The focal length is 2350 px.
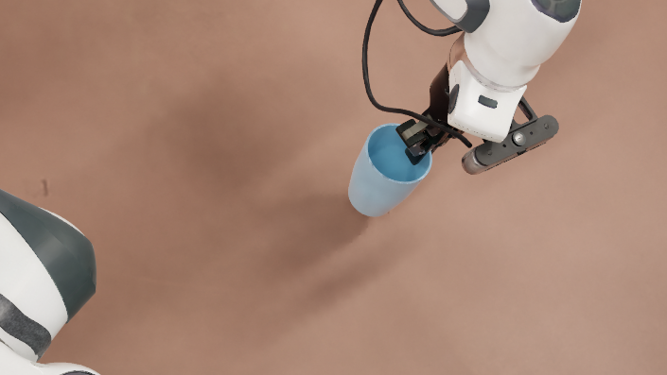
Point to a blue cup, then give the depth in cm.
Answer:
[387,170], 271.1 cm

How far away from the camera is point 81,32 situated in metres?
2.734

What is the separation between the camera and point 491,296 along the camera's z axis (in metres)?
2.745

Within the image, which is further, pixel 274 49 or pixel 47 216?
pixel 274 49

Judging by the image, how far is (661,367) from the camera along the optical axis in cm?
277.5

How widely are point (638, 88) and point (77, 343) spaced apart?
837 millimetres

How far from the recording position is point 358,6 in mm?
2882

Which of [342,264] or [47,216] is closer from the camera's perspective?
[47,216]

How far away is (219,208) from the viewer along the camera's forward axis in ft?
8.800

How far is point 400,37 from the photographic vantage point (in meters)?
2.880

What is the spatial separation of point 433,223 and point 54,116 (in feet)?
1.519

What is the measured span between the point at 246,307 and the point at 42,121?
314 millimetres

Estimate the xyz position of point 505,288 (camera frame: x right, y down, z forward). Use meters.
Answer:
(0.202, 0.119, 2.757)

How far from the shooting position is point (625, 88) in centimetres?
295.7

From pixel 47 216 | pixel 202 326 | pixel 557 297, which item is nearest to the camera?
pixel 47 216

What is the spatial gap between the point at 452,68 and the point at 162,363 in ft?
1.490

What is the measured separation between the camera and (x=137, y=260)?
2616 millimetres

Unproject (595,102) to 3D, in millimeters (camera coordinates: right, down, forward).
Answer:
(327, -106, 2930)
